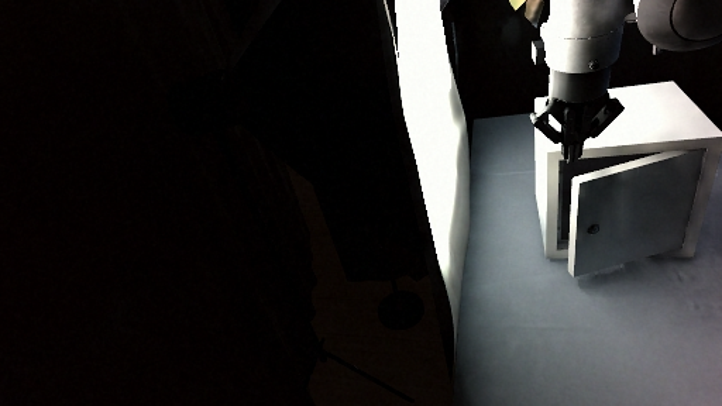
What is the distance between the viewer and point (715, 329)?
656 mm

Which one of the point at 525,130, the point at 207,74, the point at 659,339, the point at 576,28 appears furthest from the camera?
the point at 525,130

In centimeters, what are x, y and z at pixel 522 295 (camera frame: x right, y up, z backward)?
(30.4, -17.4, -79.4)

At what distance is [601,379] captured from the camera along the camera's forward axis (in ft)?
2.080

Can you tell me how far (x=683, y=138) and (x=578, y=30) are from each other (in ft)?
0.988

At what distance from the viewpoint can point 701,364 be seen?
619mm

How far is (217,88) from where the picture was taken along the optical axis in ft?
2.823

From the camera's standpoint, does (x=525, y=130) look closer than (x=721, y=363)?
No

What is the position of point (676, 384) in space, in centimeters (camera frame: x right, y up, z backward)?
(45.2, -26.0, -60.5)

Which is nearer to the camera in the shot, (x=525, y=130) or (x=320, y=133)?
(x=320, y=133)

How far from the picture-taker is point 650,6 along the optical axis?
412 mm

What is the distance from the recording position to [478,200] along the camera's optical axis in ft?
3.486

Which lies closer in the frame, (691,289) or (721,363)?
(721,363)

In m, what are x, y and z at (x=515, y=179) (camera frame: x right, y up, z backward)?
(0.402, 0.061, -1.099)

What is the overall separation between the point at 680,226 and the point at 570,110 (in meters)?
0.342

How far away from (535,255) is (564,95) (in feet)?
1.296

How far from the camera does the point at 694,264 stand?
761 mm

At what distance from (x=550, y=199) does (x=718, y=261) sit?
31.4cm

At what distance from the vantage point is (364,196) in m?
0.858

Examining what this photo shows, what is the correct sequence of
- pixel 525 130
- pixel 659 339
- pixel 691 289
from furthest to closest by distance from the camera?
pixel 525 130
pixel 691 289
pixel 659 339

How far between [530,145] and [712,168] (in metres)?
0.561

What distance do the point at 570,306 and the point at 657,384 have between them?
17.0 cm

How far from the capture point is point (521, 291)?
0.803 metres
